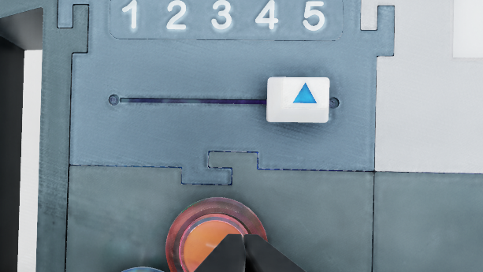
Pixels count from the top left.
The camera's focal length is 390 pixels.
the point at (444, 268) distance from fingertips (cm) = 7
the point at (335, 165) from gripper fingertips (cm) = 4
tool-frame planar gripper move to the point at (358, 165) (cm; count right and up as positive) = [+4, +2]
